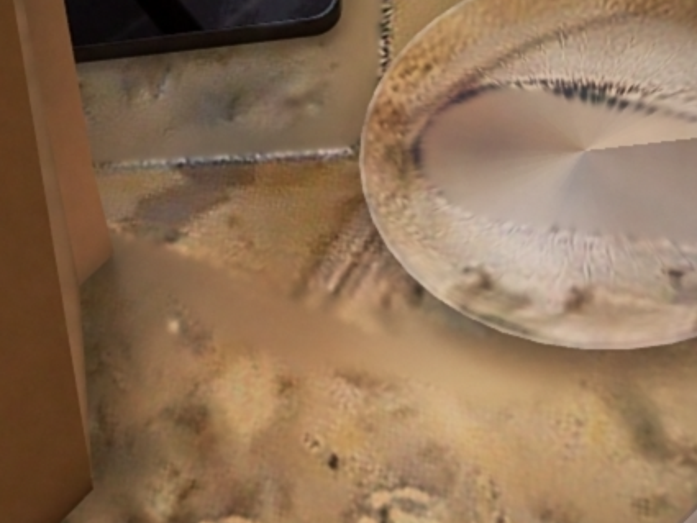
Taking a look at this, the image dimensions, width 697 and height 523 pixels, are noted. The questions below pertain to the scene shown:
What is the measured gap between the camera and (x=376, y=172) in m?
0.274

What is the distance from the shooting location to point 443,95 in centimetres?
29.3

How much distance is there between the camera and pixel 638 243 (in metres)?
0.255

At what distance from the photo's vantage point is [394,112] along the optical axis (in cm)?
28.7

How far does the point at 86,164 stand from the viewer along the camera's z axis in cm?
23.4

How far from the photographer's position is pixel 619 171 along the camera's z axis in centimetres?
26.8

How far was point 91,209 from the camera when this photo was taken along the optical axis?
0.254 meters

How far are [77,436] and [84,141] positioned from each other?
0.085 metres

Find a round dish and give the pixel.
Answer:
[627, 97]

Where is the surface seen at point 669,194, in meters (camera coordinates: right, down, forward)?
(0.096, -0.020, 0.261)

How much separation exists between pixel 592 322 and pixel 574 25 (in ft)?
0.376

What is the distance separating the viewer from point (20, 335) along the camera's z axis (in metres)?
0.188

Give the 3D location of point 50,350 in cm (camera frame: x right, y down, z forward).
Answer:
(-7.7, 2.3, 19.8)
